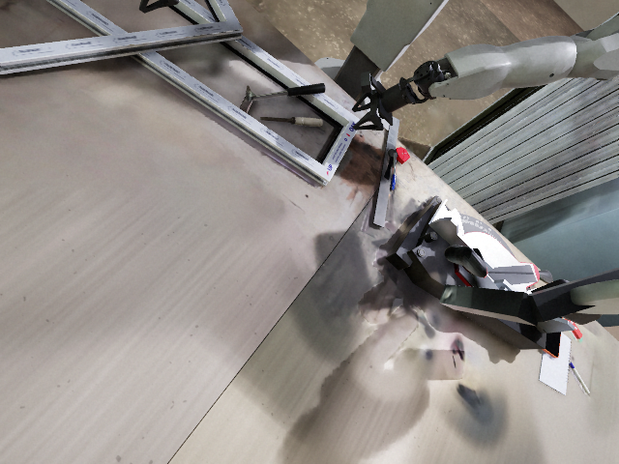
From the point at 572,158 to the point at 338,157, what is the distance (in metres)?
1.207

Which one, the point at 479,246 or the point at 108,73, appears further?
the point at 479,246

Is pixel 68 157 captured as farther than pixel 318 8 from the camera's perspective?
No

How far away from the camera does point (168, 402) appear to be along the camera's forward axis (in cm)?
63.5

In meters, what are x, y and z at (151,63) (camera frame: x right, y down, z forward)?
(-0.388, -0.414, 0.830)

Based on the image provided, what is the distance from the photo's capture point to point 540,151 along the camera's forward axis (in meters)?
1.552

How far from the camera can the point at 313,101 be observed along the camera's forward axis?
3.293ft

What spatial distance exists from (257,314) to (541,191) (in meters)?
1.601

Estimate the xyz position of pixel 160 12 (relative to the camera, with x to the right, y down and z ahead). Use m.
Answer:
(-0.407, -0.600, 0.923)

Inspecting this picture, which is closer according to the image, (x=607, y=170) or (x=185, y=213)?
(x=185, y=213)

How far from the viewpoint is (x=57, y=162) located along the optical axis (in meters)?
0.701

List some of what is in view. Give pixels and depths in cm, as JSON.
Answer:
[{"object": "grey ribbed panel", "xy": [515, 150], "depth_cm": 161.2}]

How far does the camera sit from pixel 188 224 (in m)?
0.759

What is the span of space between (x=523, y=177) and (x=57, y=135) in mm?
1858

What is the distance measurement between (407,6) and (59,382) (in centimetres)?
122.2

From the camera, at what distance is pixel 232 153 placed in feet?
2.825

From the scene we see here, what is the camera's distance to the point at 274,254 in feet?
2.661

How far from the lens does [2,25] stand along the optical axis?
0.753m
